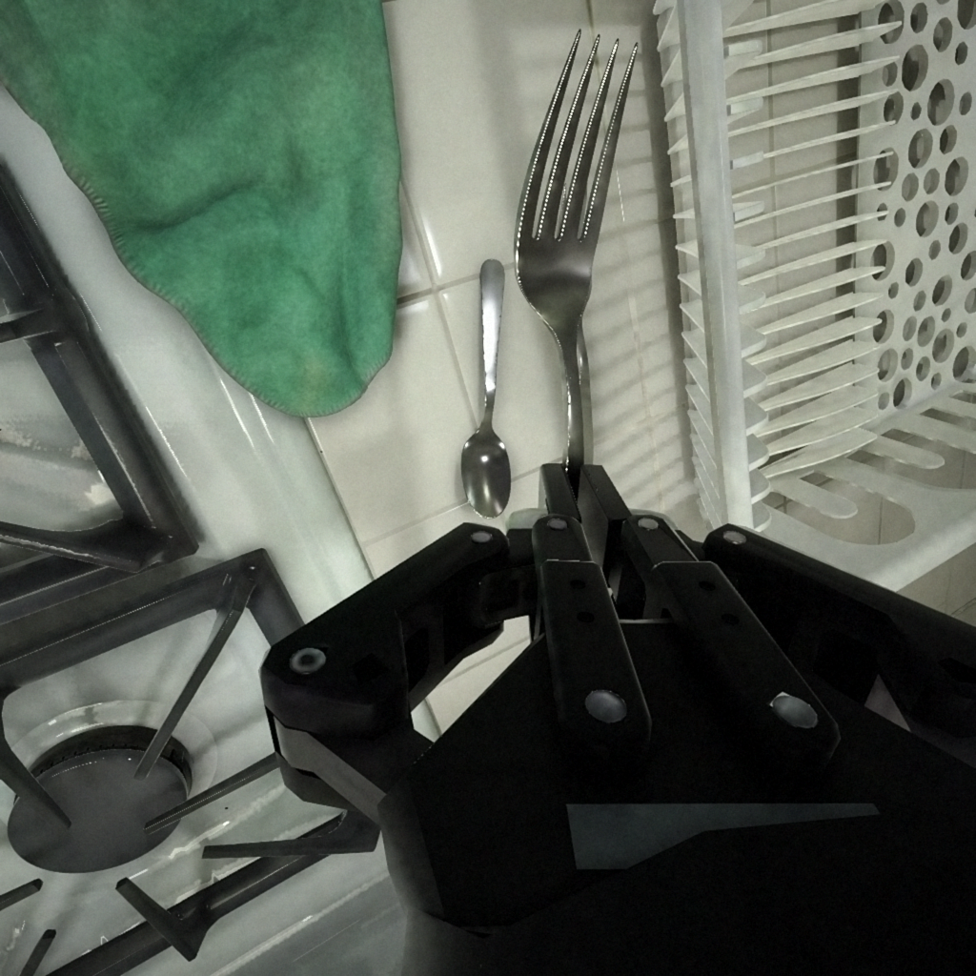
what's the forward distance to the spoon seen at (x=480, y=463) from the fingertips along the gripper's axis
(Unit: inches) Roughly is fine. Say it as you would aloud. Five inches
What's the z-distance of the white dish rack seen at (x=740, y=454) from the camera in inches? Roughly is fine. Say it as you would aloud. Eight inches
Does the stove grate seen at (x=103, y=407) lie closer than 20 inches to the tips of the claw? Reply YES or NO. YES
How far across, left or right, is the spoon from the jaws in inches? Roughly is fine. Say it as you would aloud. One inch to the left
